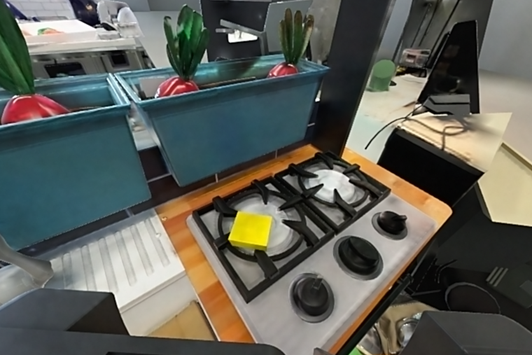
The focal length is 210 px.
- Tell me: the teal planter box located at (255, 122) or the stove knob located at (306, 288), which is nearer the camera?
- That would be the stove knob.
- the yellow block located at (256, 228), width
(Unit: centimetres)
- 4.1 centimetres, roughly.
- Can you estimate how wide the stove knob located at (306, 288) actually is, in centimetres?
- Somewhere near 3.7 centimetres.
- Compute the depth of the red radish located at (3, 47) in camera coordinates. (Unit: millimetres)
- Around 157 millimetres.
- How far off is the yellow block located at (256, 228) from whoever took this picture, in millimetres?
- Its depth is about 230 millimetres.
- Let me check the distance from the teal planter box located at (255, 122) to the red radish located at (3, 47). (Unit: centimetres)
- 22.3 centimetres or so.
